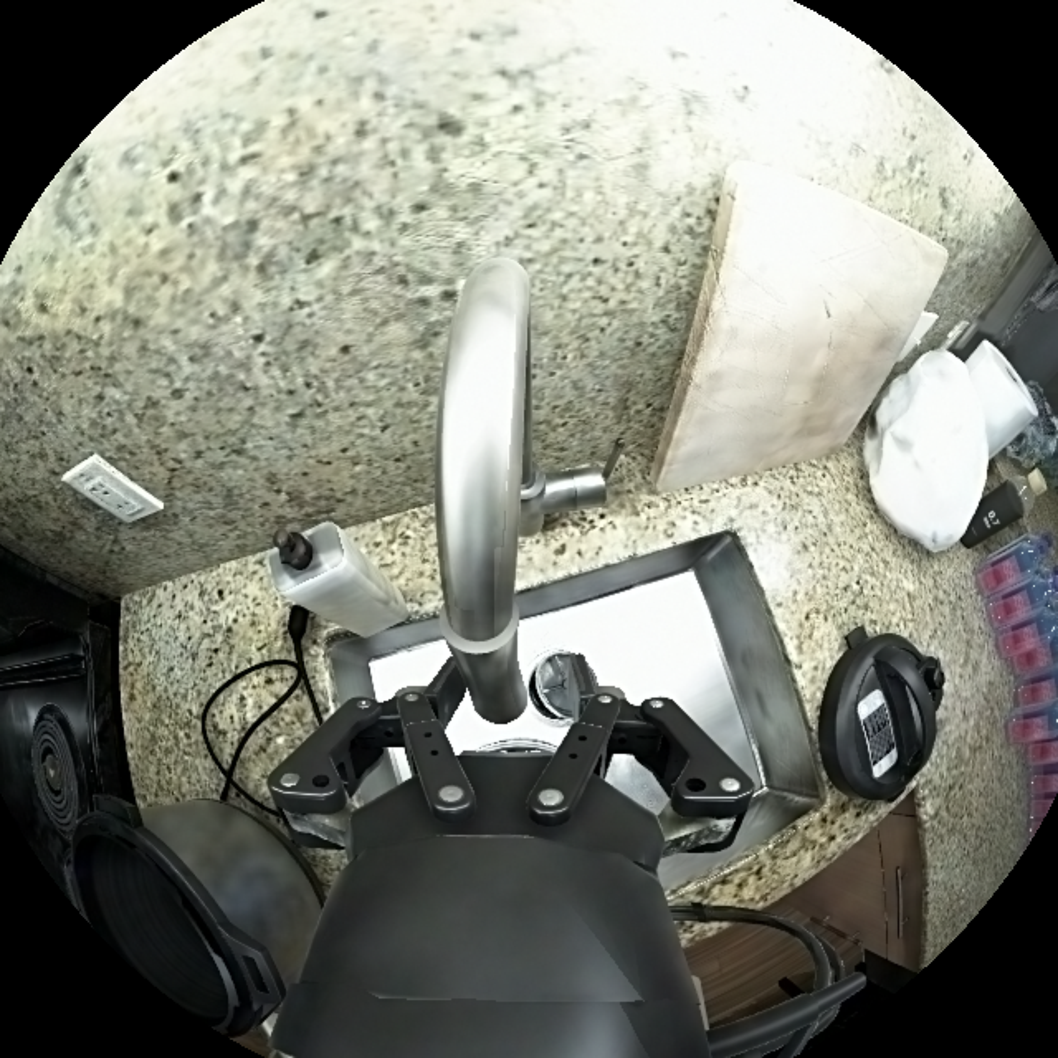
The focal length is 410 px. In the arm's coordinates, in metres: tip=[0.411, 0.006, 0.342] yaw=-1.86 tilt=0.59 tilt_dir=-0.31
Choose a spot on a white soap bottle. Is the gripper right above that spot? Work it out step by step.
White soap bottle: at (351, 604)
Going straight down, the gripper lands at: (520, 690)
Gap right in the image: about -0.142 m
Gap up in the image: about 0.057 m
Image right, in the arm's axes = (cos(yaw), sin(yaw)) = (cos(-1.86), sin(-1.86)) = (-0.285, -0.958)
Image up, in the arm's axes = (-sin(yaw), cos(yaw)) = (0.958, -0.285)
Move = gap right * image right + gap up * image up = -0.142 * (-0.285, -0.958) + 0.057 * (0.958, -0.285) = (0.095, 0.120) m
Goal = tip + move = (0.411, 0.006) + (0.095, 0.120) = (0.506, 0.126) m
Length of the move = sqrt(0.095^2 + 0.120^2) = 0.153 m
Lined up (within 0.02 m)? 0.153 >= 0.02, so no
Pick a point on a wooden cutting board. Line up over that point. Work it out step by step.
Wooden cutting board: at (838, 309)
Going straight down, the gripper lands at: (520, 690)
Gap right in the image: about 0.311 m
Gap up in the image: about 0.296 m
Image right, in the arm's axes = (cos(yaw), sin(yaw)) = (cos(-1.86), sin(-1.86)) = (-0.285, -0.958)
Image up, in the arm's axes = (-sin(yaw), cos(yaw)) = (0.958, -0.285)
Move = gap right * image right + gap up * image up = 0.311 * (-0.285, -0.958) + 0.296 * (0.958, -0.285) = (0.195, -0.382) m
Goal = tip + move = (0.411, 0.006) + (0.195, -0.382) = (0.606, -0.376) m
Length of the move = sqrt(0.195^2 + (-0.382)^2) = 0.429 m
Lined up already (within 0.02 m)? 0.429 >= 0.02, so no
